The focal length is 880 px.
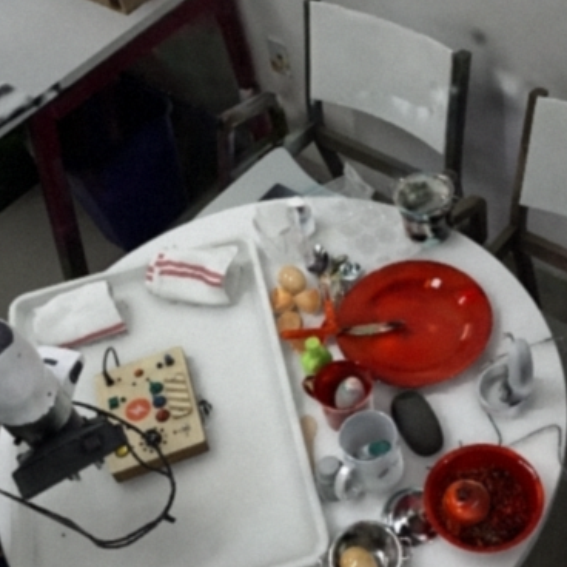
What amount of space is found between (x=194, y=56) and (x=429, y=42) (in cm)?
110.8

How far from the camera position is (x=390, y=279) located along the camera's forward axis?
149.1cm

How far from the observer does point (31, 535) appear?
1321 millimetres

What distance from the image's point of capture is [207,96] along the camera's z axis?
291.5cm

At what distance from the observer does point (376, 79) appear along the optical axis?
205.4 cm

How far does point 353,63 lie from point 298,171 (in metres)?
0.283

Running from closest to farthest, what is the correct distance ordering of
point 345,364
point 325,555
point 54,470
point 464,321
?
point 54,470
point 325,555
point 345,364
point 464,321

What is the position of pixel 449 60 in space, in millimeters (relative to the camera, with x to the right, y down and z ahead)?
(347, -465, 1840)

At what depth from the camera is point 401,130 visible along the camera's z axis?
2312mm

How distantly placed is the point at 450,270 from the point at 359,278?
0.526 feet

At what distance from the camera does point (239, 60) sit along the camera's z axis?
2511 millimetres

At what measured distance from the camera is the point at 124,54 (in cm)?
220.4

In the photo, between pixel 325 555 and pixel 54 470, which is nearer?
pixel 54 470

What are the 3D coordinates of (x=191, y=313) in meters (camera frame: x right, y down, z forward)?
(-0.158, 0.053, 1.544)

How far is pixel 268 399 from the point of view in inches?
54.94

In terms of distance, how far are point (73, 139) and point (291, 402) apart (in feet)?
5.017

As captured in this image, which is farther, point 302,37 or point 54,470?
point 302,37
